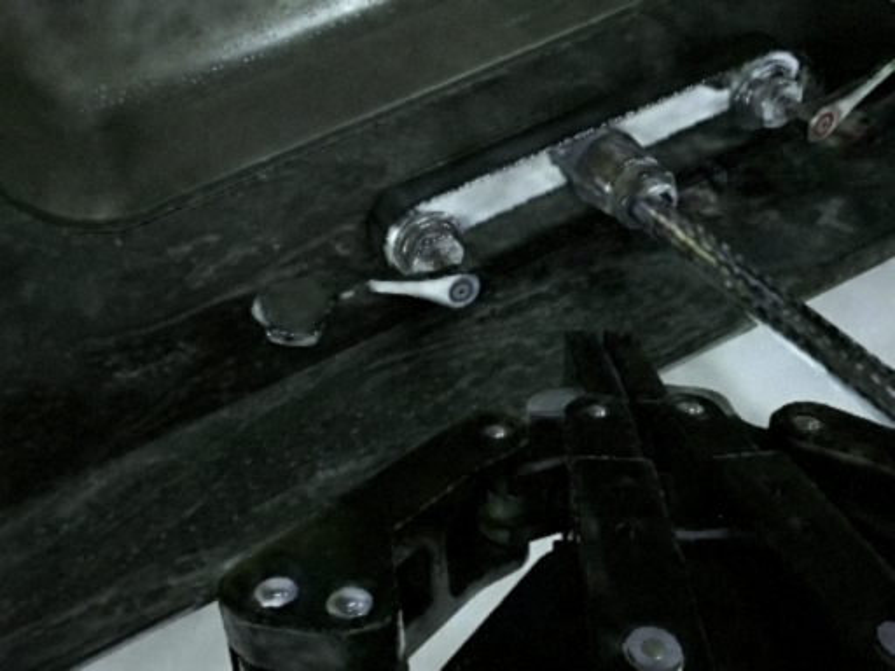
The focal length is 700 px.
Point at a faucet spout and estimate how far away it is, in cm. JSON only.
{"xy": [679, 229], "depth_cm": 30.7}
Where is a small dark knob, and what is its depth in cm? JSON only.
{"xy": [284, 311], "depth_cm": 25.8}
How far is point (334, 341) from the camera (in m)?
0.392
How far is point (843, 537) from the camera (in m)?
0.085
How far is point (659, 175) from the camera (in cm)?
33.0
